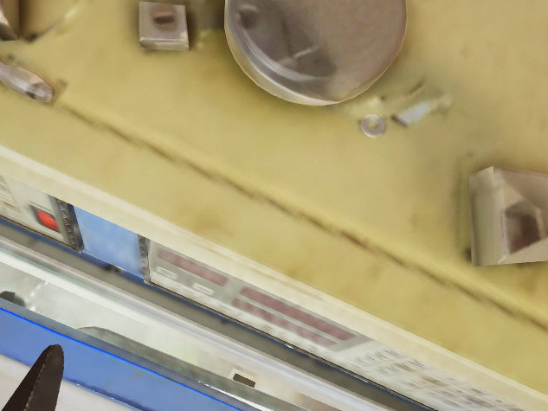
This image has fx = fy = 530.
pixel (1, 399) distance from lens (millimetres)	300
pixel (49, 402) depth from viewpoint (millimetres)	98
camera-to-pixel (186, 369) distance (millimetres)	345
camera range to pixel (509, 231) (millimetres)	196
